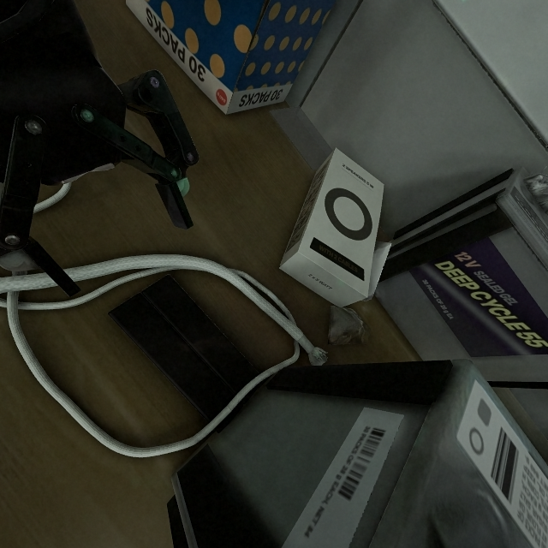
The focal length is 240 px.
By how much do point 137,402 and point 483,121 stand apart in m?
0.543

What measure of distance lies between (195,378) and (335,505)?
0.556 ft

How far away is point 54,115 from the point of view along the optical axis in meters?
0.126

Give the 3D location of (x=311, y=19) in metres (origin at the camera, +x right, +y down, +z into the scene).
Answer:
(0.054, -0.369, 0.350)

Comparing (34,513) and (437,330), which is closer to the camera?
(34,513)

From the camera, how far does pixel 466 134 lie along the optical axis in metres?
0.355

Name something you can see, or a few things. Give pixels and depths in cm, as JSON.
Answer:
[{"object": "thin white cord", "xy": [26, 350], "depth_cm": 18.9}, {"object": "white rope", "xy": [315, 353], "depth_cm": 28.3}, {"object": "white product box", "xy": [336, 217], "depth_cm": 34.0}, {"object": "black bar", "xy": [190, 339], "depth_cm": 24.1}, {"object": "translucent grey sheet", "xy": [300, 135], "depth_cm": 46.8}]

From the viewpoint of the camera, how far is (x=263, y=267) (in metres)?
0.327

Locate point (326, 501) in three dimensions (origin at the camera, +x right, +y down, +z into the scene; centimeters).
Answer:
(2.1, 9.2, 9.7)

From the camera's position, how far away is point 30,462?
17.8 cm

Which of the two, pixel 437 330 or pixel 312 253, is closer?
pixel 312 253

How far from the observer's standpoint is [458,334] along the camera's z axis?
33.4cm

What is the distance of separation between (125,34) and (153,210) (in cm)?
30.7

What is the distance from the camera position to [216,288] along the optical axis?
0.288 meters

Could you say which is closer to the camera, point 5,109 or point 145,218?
point 5,109

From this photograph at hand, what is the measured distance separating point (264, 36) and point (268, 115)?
0.452 feet

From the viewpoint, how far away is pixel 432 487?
0.080 meters

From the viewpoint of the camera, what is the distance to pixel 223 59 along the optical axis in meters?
0.339
